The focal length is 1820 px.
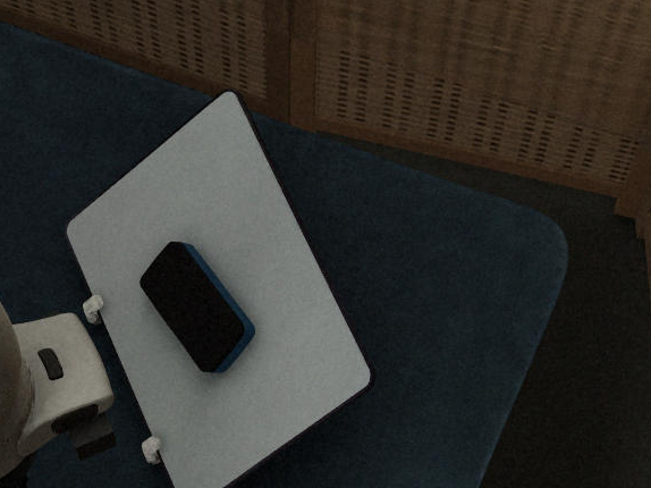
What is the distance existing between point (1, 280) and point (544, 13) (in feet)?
2.57

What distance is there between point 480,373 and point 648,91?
710 mm

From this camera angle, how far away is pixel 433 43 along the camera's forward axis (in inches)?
88.40

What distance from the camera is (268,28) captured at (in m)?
2.31

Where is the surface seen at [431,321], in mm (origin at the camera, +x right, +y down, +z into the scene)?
(96, 71, 1653)

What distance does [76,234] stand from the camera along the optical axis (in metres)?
1.63

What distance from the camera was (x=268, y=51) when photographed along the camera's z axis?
7.736ft

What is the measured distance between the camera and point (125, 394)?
63.66 inches

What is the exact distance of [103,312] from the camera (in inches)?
63.09

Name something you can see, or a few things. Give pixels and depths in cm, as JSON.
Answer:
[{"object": "small whiteboard", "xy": [204, 447], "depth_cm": 152.4}]

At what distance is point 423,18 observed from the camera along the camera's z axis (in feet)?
7.22

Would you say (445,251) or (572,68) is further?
(572,68)

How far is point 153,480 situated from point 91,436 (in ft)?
1.54

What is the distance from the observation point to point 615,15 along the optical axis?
209.5 cm

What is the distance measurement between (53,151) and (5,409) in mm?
706

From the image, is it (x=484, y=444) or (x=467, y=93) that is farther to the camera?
(x=467, y=93)

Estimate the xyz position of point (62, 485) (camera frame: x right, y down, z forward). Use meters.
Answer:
(-0.227, 0.208, 1.580)
